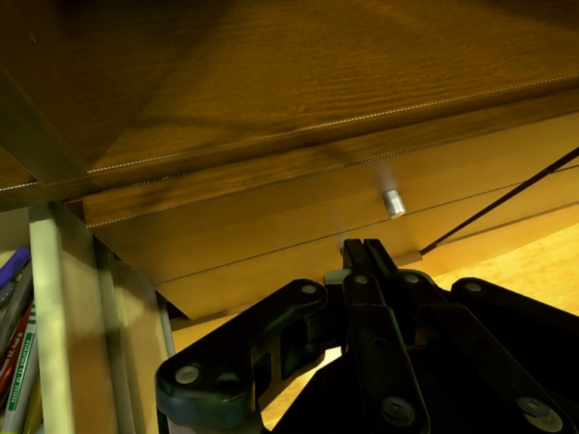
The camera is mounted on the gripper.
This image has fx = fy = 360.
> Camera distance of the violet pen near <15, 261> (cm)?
23.9 cm.
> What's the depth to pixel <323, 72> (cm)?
18.8 cm.
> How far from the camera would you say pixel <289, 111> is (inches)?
6.9 in.
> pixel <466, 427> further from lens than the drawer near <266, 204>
No.
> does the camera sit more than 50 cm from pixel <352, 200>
No.
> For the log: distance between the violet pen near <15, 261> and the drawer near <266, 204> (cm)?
17.8 cm.
